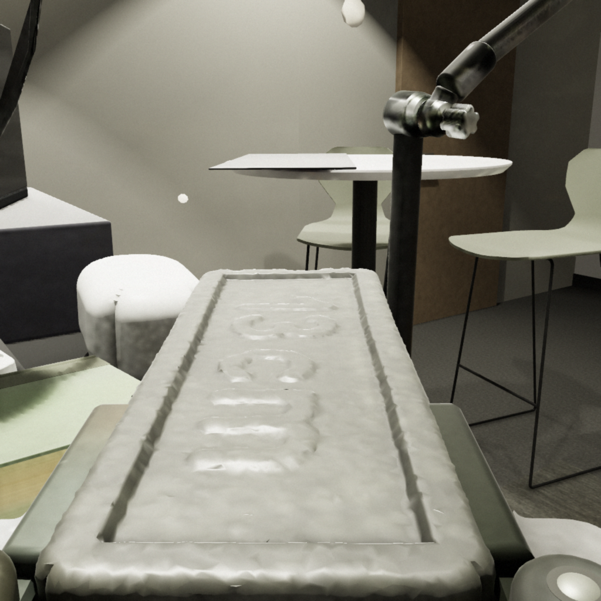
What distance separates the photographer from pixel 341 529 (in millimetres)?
74

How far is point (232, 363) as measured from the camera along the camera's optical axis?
120 millimetres

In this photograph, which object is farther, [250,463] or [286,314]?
[286,314]

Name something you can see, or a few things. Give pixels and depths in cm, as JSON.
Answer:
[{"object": "chair", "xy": [527, 254], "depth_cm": 190.7}, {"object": "desk mat", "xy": [275, 161], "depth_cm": 165.5}]

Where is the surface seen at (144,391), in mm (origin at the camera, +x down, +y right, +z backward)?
(15, -26, -106)

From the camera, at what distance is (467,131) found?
38.4 cm

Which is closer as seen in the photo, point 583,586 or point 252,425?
point 583,586

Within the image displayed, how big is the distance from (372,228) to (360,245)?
0.060 m

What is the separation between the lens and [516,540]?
0.071m

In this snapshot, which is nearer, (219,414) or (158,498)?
(158,498)

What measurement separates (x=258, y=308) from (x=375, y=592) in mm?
93

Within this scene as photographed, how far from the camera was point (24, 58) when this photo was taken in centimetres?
43.1

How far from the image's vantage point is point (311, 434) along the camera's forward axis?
94mm

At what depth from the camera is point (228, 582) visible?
65mm

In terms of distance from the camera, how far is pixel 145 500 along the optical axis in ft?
0.262

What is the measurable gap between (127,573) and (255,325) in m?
0.079

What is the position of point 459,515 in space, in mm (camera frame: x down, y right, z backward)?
(25, 19, -75)
